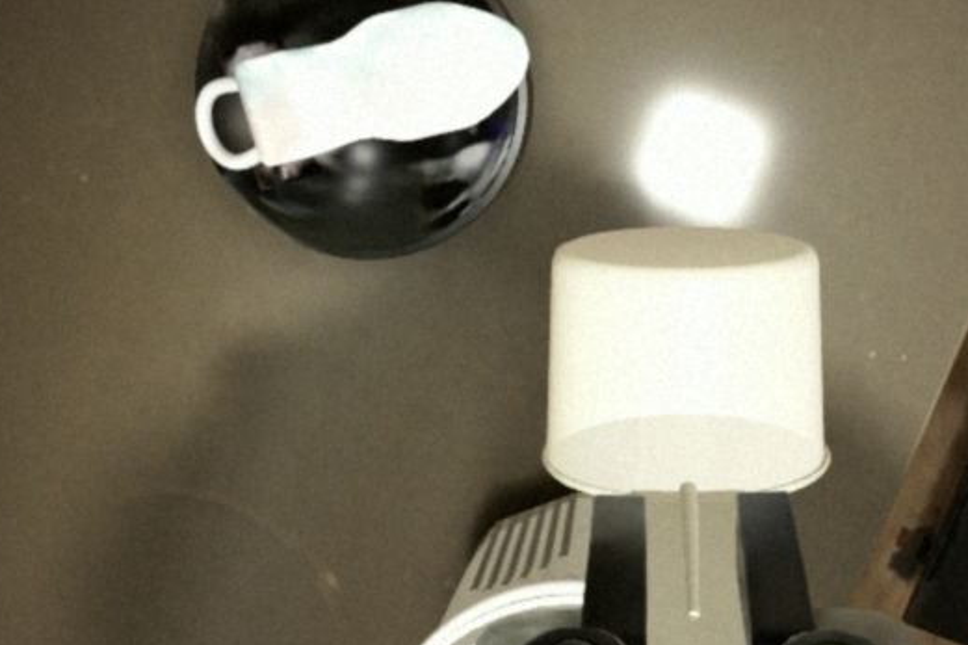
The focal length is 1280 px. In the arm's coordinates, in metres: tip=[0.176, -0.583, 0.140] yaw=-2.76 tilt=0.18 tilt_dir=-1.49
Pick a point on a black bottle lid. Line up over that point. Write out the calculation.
Black bottle lid: pixel (329, 38)
Where the gripper would land: (630, 316)
Error right in the image ≈ -0.083 m
Error up in the image ≈ 0.083 m
Image right, in the arm's axes = (cos(yaw), sin(yaw)) = (cos(-2.76), sin(-2.76)) = (-0.928, -0.372)
Image up, in the arm's axes = (-sin(yaw), cos(yaw)) = (0.372, -0.928)
Move = error right · image right + error up · image up = -0.083 · (-0.928, -0.372) + 0.083 · (0.372, -0.928) = (0.108, -0.046) m
New position = tip + move = (0.176, -0.583) + (0.108, -0.046) = (0.284, -0.629) m
Length of the move = √(0.108² + (-0.046)²) = 0.117 m
Already lined up (within 0.02 m)? 0.117 ≥ 0.02, so no
